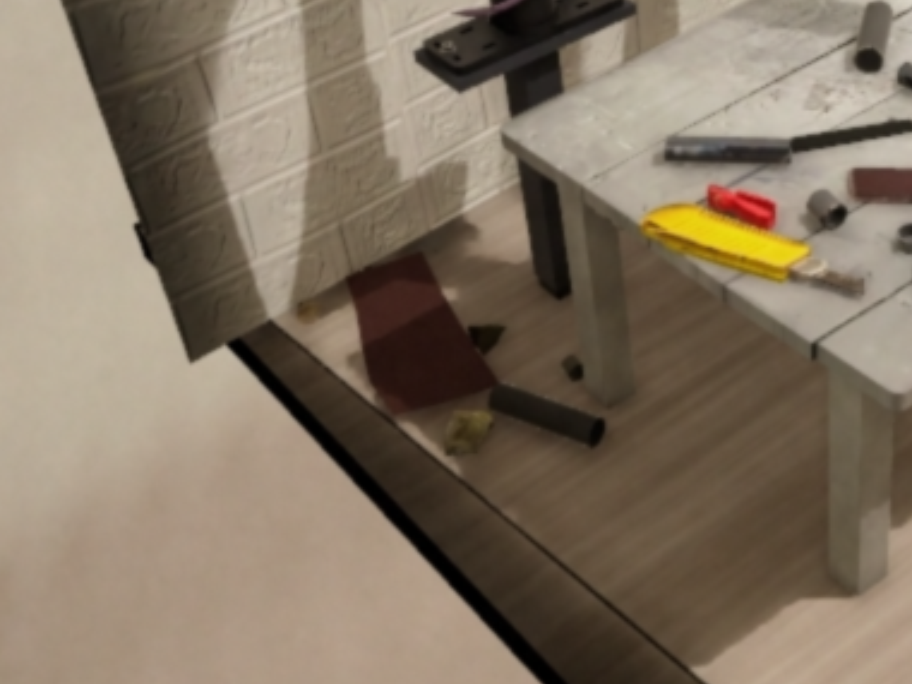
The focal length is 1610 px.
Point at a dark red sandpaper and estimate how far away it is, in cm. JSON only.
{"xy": [409, 339], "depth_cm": 173.9}
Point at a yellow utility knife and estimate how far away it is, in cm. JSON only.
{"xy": [745, 248], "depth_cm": 129.5}
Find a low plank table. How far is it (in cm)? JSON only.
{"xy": [615, 114], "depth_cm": 147.8}
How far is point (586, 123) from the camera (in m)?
1.470
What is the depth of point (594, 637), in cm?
142.2
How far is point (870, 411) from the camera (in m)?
1.289
